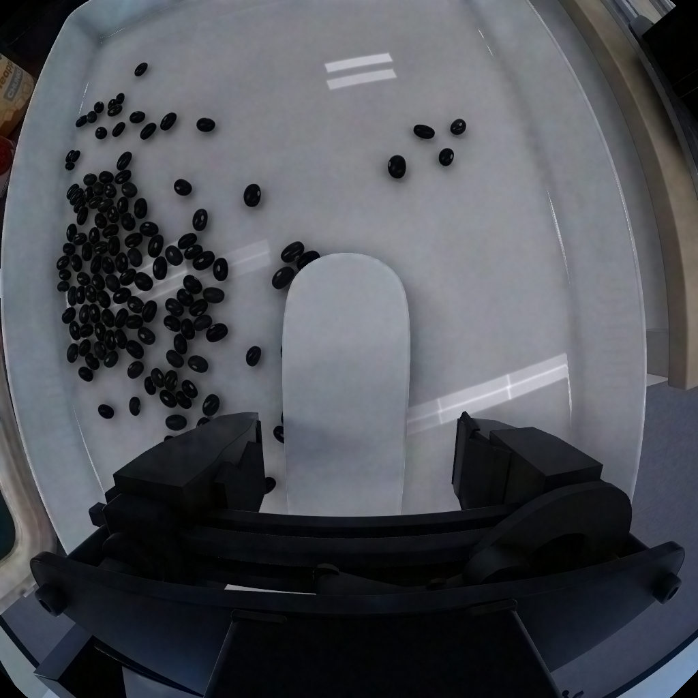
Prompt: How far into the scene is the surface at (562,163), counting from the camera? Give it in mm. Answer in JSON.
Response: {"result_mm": 98}

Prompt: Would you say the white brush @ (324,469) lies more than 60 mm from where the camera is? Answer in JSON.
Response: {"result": true}

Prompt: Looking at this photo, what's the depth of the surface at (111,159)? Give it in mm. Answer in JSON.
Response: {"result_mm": 109}

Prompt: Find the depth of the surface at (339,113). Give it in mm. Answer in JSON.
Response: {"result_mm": 108}

